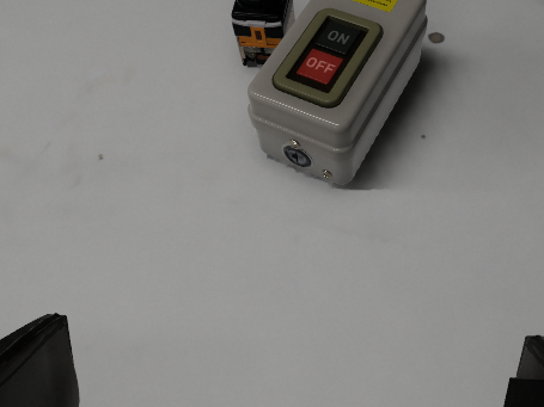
Question: How far must I translate sideways so my jaws align with point [129, 265]?
[A] right by 3 inches
[B] left by 3 inches
Answer: B

Question: Is the grey switch box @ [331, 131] sitting left or right of the fingertips?
[A] left
[B] right
Answer: B

Question: How far ahead of the fingertips is the grey switch box, measured along the gripper's pointing direction?
[A] 6 inches
[B] 12 inches
Answer: A

